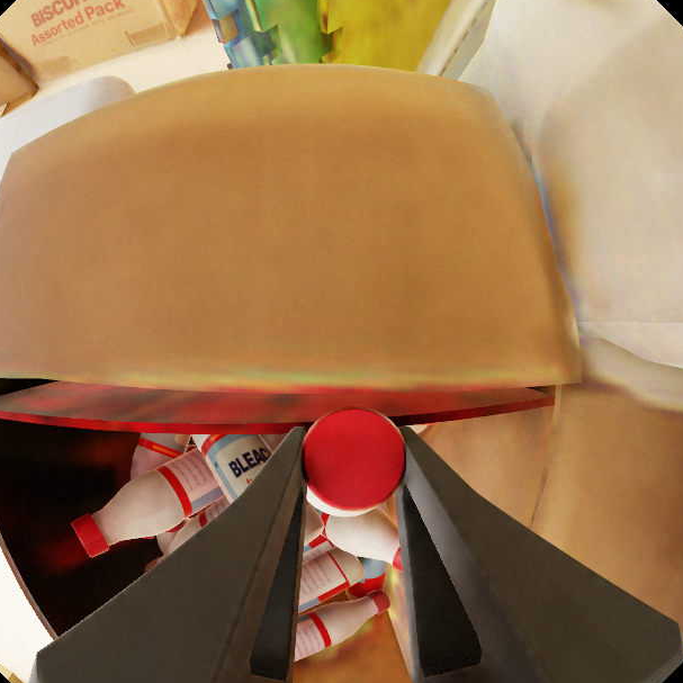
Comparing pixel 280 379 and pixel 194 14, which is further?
pixel 194 14

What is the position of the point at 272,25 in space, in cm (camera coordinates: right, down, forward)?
(-4.1, -19.5, 12.9)

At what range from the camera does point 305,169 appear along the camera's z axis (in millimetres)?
79

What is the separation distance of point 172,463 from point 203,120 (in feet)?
0.642

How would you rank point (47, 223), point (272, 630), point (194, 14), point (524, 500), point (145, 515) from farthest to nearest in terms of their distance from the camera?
point (194, 14) > point (145, 515) > point (524, 500) > point (47, 223) > point (272, 630)

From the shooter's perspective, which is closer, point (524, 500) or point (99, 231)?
point (99, 231)

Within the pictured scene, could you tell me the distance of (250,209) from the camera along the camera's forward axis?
0.077m

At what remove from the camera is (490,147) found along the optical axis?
0.085 meters

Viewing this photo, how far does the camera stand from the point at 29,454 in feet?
0.336

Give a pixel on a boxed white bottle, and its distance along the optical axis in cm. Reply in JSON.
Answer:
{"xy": [144, 508], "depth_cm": 14.7}

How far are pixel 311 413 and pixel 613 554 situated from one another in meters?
0.118

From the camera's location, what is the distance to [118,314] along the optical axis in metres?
0.074

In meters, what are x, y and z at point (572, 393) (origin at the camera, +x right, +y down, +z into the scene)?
(0.078, 0.017, 0.090)

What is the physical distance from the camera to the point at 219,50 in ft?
1.171

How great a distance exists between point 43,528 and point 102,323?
0.139 meters

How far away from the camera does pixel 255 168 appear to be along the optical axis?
7.8 cm

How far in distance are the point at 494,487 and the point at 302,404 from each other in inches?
3.64

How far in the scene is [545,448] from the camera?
9.2 cm
